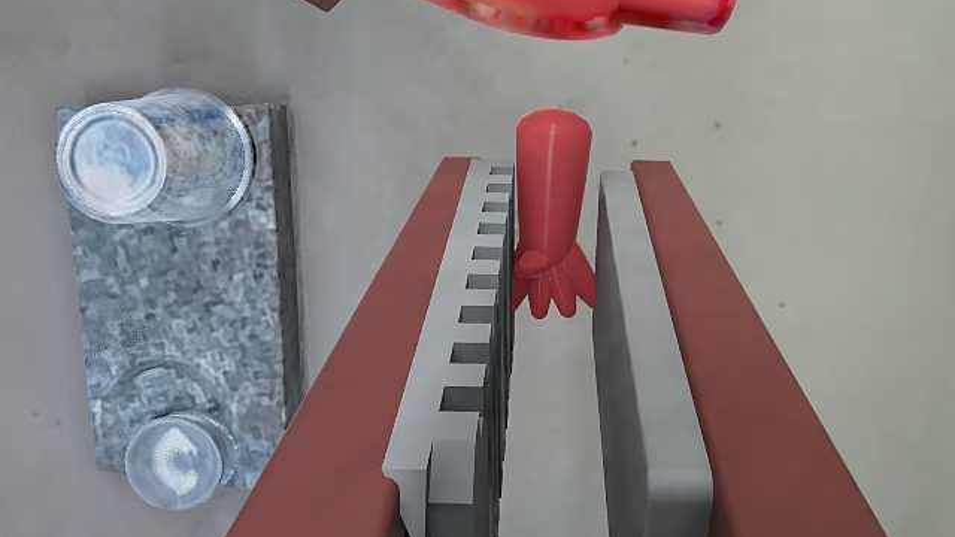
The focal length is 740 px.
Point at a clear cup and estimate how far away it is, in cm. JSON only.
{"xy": [155, 134], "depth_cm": 17.3}
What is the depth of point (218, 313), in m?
0.21
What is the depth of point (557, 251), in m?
0.07
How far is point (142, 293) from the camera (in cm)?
21.4
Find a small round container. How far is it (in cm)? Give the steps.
Location: (176, 479)
Edges: (125, 462), (226, 462)
Size in the image = 226 - 125 = 101 px
True size ≈ 2.8 cm
Depth = focal length · true size / size in the image = 740 · 2.8 / 101 = 20.5 cm
